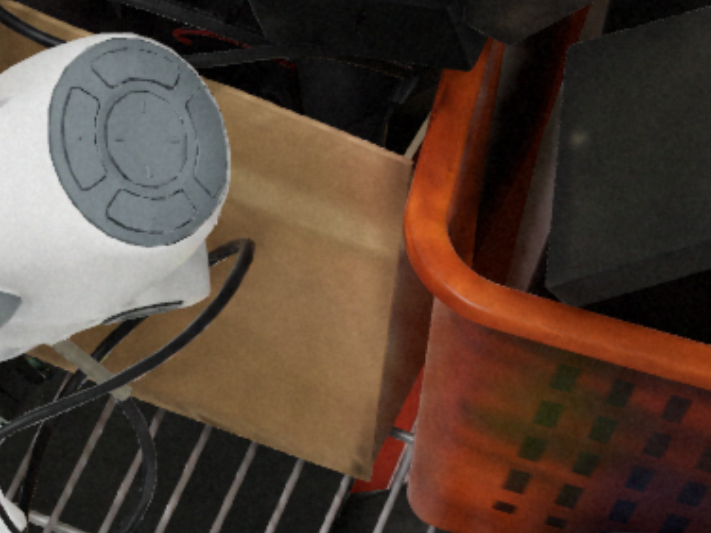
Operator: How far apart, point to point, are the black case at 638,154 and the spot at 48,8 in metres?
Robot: 0.25 meters
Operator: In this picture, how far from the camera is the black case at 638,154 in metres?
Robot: 1.45 meters.
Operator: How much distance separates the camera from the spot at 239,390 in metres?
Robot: Roughly 1.63 meters.
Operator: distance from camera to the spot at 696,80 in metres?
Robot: Estimated at 1.45 meters.
